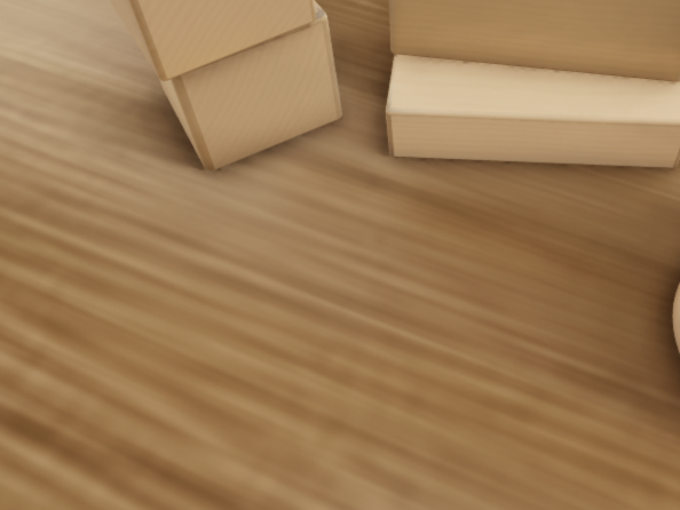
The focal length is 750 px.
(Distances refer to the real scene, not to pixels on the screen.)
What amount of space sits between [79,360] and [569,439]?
0.08 metres

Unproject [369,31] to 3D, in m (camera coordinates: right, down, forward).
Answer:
(0.007, -0.056, 0.181)

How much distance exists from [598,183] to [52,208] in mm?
111

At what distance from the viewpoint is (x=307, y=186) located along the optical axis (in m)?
0.16

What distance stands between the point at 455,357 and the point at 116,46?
115 millimetres

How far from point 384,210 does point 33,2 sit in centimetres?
11.5

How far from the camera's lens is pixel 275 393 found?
133 mm

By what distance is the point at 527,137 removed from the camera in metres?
0.15

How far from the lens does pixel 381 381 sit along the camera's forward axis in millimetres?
132

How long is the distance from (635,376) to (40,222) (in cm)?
11.7

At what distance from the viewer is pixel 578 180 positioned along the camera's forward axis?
0.490 feet

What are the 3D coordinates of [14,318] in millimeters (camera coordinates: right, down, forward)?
(-57, 10, 147)

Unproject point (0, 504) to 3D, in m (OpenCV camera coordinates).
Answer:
(-0.050, 0.037, 0.129)

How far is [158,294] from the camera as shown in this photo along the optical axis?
0.15 meters

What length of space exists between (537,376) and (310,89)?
73 mm

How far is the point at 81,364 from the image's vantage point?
0.461 feet

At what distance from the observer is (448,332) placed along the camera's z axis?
0.442 ft

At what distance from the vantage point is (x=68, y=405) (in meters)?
0.14
